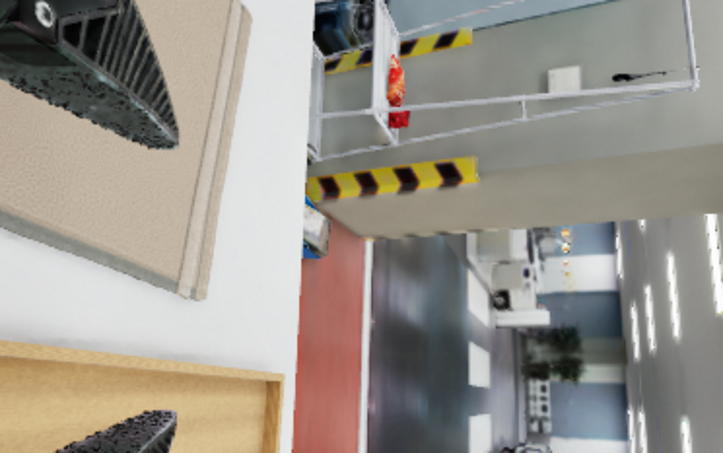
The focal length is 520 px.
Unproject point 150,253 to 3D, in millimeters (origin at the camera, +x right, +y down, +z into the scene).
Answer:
(-173, 23, 422)

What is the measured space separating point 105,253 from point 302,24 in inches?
18.51

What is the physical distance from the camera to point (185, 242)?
462 millimetres

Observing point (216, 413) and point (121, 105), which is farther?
point (216, 413)

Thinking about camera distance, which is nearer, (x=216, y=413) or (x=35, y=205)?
(x=35, y=205)

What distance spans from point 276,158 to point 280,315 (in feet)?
0.617

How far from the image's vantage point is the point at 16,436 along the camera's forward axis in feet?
0.980

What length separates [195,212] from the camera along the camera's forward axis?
479 millimetres

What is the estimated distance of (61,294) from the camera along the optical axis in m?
0.347

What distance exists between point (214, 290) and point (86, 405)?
17.2cm

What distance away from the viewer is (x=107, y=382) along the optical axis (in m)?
0.364

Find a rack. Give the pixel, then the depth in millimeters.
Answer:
[376,78], 2091 millimeters

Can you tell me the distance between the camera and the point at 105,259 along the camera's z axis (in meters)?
0.380

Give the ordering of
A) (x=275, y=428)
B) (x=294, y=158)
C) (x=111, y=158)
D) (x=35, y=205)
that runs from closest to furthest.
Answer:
(x=35, y=205)
(x=111, y=158)
(x=275, y=428)
(x=294, y=158)

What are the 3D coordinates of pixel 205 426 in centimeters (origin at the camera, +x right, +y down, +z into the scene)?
(-14.4, 18.0, 45.4)

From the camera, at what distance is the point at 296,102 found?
699 millimetres

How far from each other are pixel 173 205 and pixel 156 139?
0.978 feet

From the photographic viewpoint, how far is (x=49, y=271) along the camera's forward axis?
0.342 m
